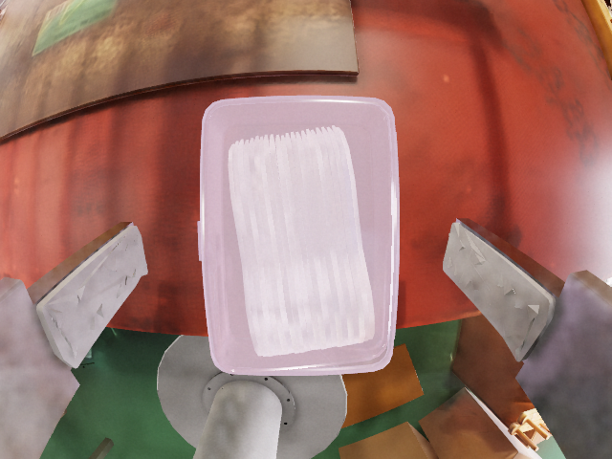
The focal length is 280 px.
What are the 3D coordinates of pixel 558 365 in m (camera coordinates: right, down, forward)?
(0.043, 0.023, 0.030)

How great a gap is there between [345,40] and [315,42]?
13 mm

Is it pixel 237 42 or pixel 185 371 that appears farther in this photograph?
pixel 185 371

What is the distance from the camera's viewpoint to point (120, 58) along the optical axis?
0.093m

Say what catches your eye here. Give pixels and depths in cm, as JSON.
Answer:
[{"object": "translucent plastic box", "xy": [261, 216], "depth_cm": 7.7}]

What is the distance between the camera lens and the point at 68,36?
90mm

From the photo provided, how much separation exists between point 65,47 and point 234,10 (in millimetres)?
102

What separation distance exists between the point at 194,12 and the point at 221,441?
59.8cm

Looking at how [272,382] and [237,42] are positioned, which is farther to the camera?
[272,382]

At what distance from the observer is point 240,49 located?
0.096 metres

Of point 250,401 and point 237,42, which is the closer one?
point 237,42

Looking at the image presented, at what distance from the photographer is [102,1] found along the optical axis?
90mm

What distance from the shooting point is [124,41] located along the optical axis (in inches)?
3.65

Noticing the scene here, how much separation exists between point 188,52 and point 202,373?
73.6 cm

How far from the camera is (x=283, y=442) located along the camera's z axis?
0.649 m

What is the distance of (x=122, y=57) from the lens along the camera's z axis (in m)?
0.093

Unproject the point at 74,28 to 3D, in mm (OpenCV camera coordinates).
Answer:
(-132, -115, 90)

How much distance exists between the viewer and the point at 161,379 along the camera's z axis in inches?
24.75
